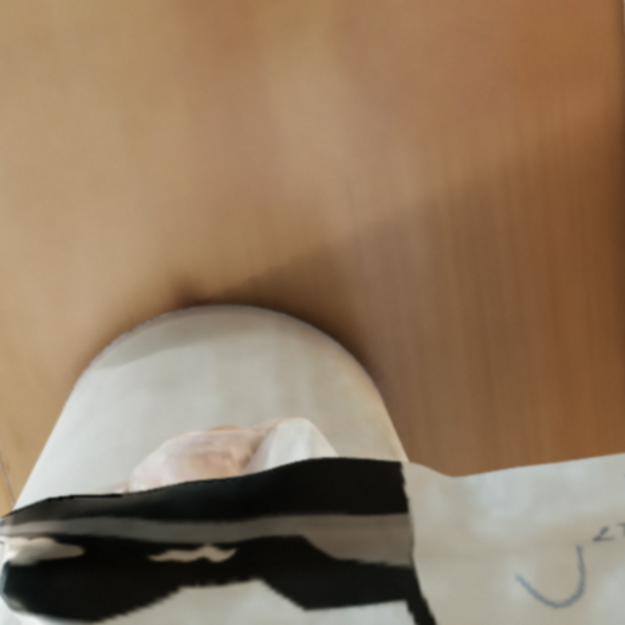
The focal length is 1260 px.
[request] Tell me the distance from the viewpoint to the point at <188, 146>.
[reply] The point at <188, 146> sits about 532 millimetres away.
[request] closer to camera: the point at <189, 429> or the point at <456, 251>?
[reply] The nearer one is the point at <189, 429>.
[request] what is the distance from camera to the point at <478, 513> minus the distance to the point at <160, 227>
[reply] Close to -419 millimetres.
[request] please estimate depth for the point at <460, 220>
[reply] Estimated at 550 millimetres.
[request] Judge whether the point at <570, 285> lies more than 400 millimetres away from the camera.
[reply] Yes.
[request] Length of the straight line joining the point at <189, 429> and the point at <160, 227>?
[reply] About 146 millimetres apart.
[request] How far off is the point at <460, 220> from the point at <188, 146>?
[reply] Around 120 millimetres, point to point.
